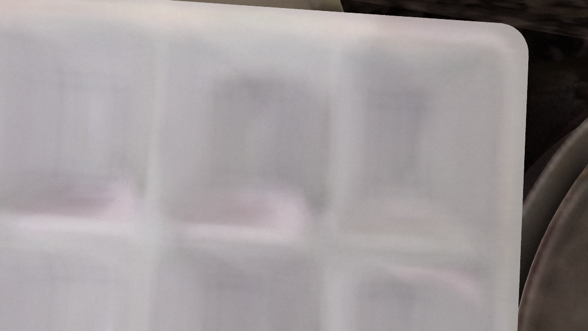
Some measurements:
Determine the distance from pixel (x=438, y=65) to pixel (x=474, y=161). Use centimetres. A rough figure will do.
About 2 centimetres
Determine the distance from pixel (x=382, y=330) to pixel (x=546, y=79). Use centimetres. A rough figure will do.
About 16 centimetres
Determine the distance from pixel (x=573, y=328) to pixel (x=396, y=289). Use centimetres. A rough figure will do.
About 6 centimetres
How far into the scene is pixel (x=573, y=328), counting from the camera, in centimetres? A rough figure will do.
About 17 centimetres
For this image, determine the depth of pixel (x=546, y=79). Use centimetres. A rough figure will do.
About 25 centimetres
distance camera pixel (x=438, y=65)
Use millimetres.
About 131 millimetres
